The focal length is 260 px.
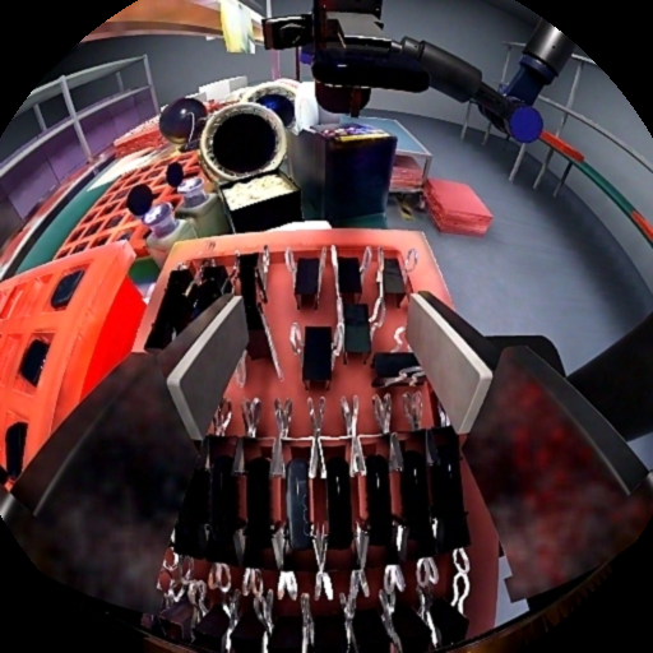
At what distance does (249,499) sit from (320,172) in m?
0.347

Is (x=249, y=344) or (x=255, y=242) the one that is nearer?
(x=249, y=344)

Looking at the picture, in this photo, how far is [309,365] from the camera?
134 millimetres

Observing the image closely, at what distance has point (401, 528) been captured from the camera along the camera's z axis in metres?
0.085

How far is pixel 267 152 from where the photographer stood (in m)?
0.357

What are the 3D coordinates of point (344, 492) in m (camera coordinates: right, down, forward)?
(0.007, 0.064, 0.086)

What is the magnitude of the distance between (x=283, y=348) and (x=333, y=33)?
8.70 inches

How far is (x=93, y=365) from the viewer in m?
0.140

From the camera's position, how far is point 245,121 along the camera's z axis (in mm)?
308

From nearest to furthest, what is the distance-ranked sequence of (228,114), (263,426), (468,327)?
(468,327), (263,426), (228,114)

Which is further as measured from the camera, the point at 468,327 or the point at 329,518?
the point at 329,518

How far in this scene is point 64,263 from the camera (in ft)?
0.513

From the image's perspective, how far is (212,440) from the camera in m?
0.102

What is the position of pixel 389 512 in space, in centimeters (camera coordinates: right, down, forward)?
(2.5, 7.3, 8.2)

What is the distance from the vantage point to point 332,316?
0.172 meters

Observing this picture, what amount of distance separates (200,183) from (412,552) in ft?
1.309

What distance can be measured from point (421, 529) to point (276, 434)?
3.47 inches
